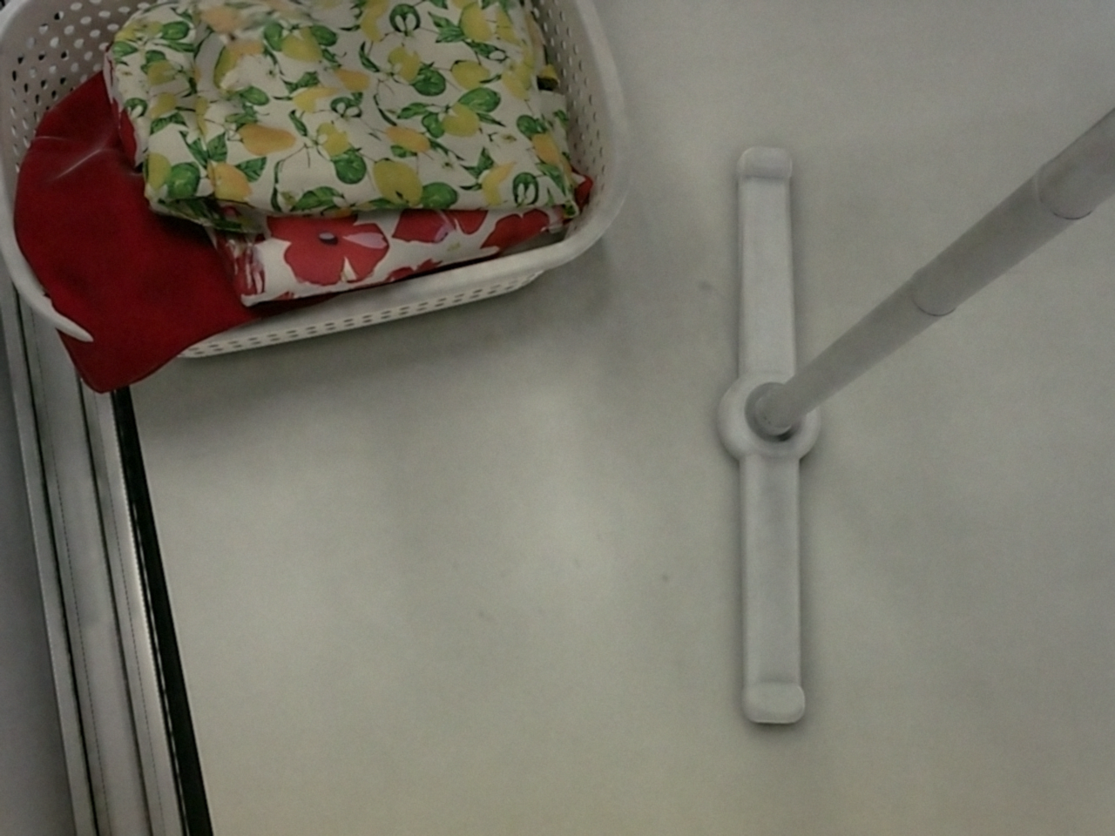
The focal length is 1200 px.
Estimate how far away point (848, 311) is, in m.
0.780
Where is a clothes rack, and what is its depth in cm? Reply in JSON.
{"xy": [788, 427], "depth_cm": 72.1}
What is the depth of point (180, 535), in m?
0.698
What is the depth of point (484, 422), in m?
0.735
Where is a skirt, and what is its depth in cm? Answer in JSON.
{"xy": [275, 96], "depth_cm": 64.9}
